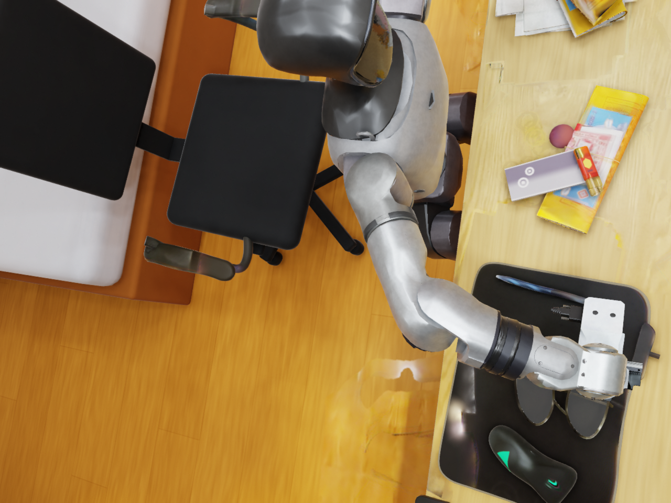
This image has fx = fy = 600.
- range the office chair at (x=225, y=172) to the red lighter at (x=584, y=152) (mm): 967
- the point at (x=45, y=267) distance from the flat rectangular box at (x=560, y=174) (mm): 1558
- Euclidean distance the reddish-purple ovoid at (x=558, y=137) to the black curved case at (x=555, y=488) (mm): 530
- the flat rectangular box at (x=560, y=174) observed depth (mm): 929
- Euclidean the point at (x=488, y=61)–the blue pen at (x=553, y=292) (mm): 411
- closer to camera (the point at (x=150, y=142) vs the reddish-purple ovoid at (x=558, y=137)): reddish-purple ovoid at (x=558, y=137)
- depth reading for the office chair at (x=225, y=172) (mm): 1602
